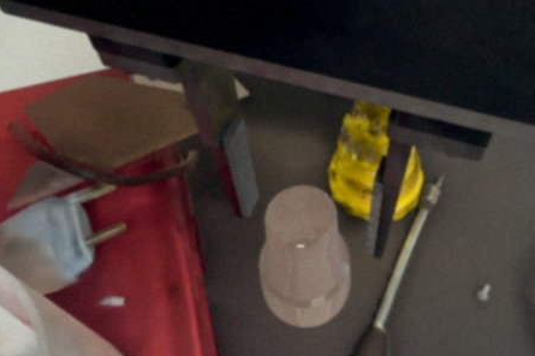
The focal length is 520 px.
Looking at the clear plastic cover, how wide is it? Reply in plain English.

The real width of the clear plastic cover is roughly 4.3 centimetres.

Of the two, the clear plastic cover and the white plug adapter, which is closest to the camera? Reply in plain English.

When the clear plastic cover and the white plug adapter are compared by distance to the camera, the closer is the white plug adapter.

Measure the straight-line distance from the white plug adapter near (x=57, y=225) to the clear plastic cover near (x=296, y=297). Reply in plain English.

The 3D distance between the white plug adapter near (x=57, y=225) and the clear plastic cover near (x=296, y=297) comes to 10.3 centimetres.

